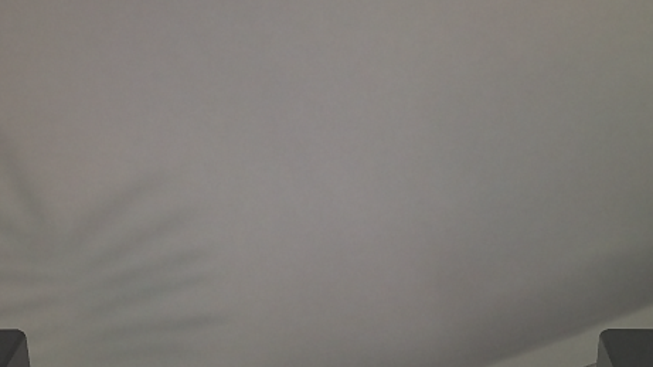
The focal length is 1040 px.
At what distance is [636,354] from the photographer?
10.8cm

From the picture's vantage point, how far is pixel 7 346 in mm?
112

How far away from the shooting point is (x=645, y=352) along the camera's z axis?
0.355 ft

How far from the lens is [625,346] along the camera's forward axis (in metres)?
0.109

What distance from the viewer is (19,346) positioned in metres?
0.113
